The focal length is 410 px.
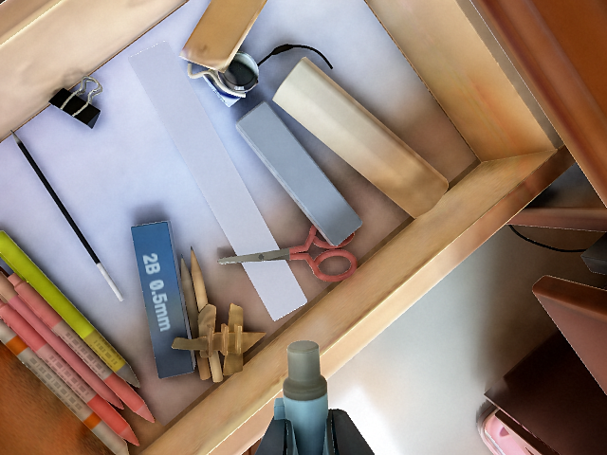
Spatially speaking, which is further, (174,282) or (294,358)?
(174,282)

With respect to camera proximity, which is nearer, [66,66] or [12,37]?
[12,37]

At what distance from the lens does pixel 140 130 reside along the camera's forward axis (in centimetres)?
27.4

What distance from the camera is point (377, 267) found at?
0.915ft

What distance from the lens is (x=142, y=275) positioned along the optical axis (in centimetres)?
26.6

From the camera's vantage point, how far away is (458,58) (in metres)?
0.255

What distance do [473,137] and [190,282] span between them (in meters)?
0.226

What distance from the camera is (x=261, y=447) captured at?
7.5cm

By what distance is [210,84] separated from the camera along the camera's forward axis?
27.5 cm

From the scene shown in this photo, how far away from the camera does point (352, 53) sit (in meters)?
0.292

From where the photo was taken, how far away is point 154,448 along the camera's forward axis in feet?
0.916

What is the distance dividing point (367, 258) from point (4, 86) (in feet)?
0.800

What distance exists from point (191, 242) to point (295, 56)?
5.80 inches

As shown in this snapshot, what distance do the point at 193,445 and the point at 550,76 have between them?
9.75 inches

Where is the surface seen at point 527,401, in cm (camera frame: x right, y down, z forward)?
(43.3, 33.6, 79.6)

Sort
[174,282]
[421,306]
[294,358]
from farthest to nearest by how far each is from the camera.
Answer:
[421,306] → [174,282] → [294,358]

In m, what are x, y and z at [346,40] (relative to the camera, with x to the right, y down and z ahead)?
(0.030, -0.132, 0.291)
